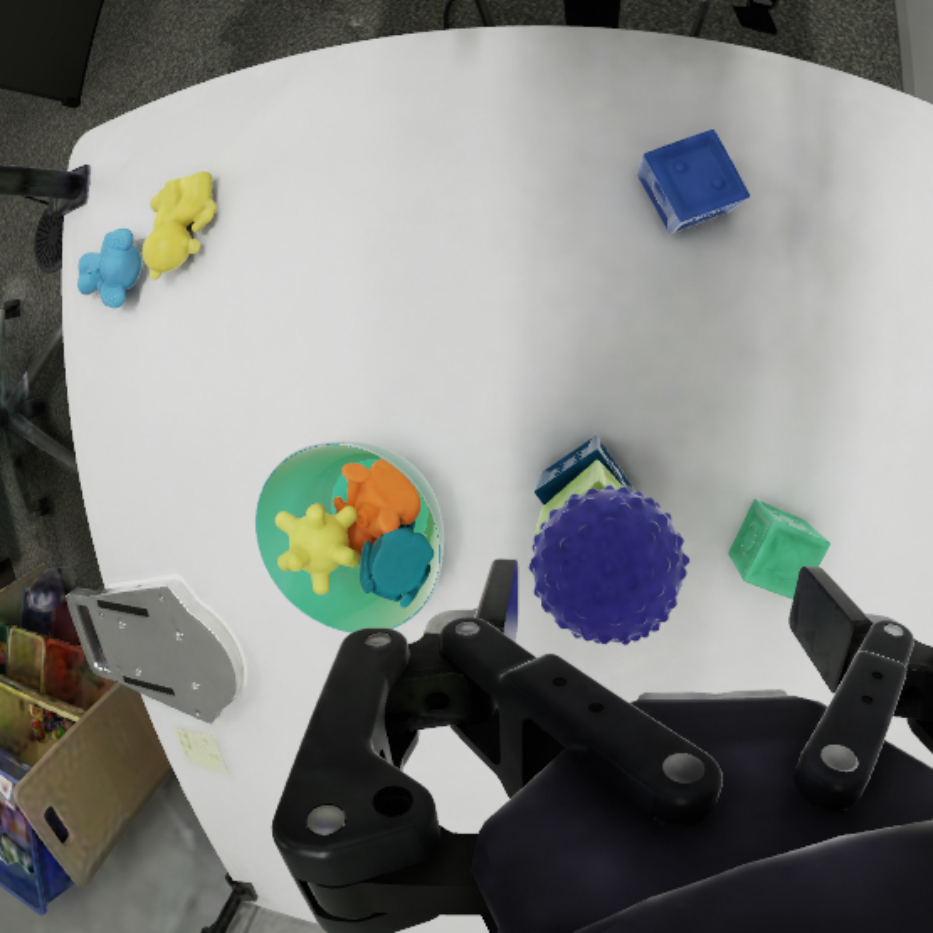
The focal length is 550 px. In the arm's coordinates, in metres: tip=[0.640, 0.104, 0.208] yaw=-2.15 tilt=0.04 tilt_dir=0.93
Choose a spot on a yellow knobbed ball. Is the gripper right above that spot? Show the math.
Yellow knobbed ball: pixel (328, 533)
Going straight down, the gripper lands at: (614, 425)
Gap right in the picture ≈ -0.208 m
Gap up in the picture ≈ -0.069 m
Picture right, in the arm's axes = (cos(yaw), sin(yaw)) = (cos(-2.15), sin(-2.15)) = (-0.547, -0.837)
Picture up, in the arm's axes = (-sin(yaw), cos(yaw)) = (0.837, -0.547)
Move = gap right × picture right + gap up × picture up = -0.208 × (-0.547, -0.837) + (-0.069) × (0.837, -0.547) = (0.056, 0.212) m
New position = tip + move = (0.640, 0.104) + (0.056, 0.212) = (0.696, 0.316) m
Distance to move = √(0.056² + 0.212²) = 0.219 m
Lined up (within 0.02 m)? 0.219 ≥ 0.02, so no
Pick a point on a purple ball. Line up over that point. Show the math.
Purple ball: pixel (624, 565)
Going straight down, the gripper lands at: (614, 425)
Gap right in the picture ≈ -0.003 m
Gap up in the picture ≈ -0.033 m
Picture right, in the arm's axes = (cos(yaw), sin(yaw)) = (cos(-2.15), sin(-2.15)) = (-0.547, -0.837)
Picture up, in the arm's axes = (-sin(yaw), cos(yaw)) = (0.837, -0.547)
Move = gap right × picture right + gap up × picture up = -0.003 × (-0.547, -0.837) + (-0.033) × (0.837, -0.547) = (-0.026, 0.021) m
New position = tip + move = (0.640, 0.104) + (-0.026, 0.021) = (0.614, 0.125) m
Distance to move = √((-0.026)² + 0.021²) = 0.033 m
Lined up already (within 0.02 m)? 0.033 ≥ 0.02, so no
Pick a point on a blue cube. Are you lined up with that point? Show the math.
Blue cube: pixel (710, 184)
Going straight down, the gripper lands at: (614, 425)
Gap right in the picture ≈ 0.055 m
Gap up in the picture ≈ 0.179 m
Picture right, in the arm's axes = (cos(yaw), sin(yaw)) = (cos(-2.15), sin(-2.15)) = (-0.547, -0.837)
Picture up, in the arm's axes = (-sin(yaw), cos(yaw)) = (0.837, -0.547)
Move = gap right × picture right + gap up × picture up = 0.055 × (-0.547, -0.837) + 0.179 × (0.837, -0.547) = (0.120, -0.144) m
New position = tip + move = (0.640, 0.104) + (0.120, -0.144) = (0.760, -0.040) m
Distance to move = √(0.120² + (-0.144)²) = 0.187 m
Lined up (within 0.02 m)? 0.187 ≥ 0.02, so no
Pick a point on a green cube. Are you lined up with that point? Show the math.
Green cube: pixel (782, 537)
Going straight down, the gripper lands at: (614, 425)
Gap right in the picture ≈ 0.128 m
Gap up in the picture ≈ -0.067 m
Picture right, in the arm's axes = (cos(yaw), sin(yaw)) = (cos(-2.15), sin(-2.15)) = (-0.547, -0.837)
Picture up, in the arm's axes = (-sin(yaw), cos(yaw)) = (0.837, -0.547)
Move = gap right × picture right + gap up × picture up = 0.128 × (-0.547, -0.837) + (-0.067) × (0.837, -0.547) = (-0.126, -0.070) m
New position = tip + move = (0.640, 0.104) + (-0.126, -0.070) = (0.514, 0.034) m
Distance to move = √((-0.126)² + (-0.070)²) = 0.144 m
Lined up (within 0.02 m)? 0.144 ≥ 0.02, so no
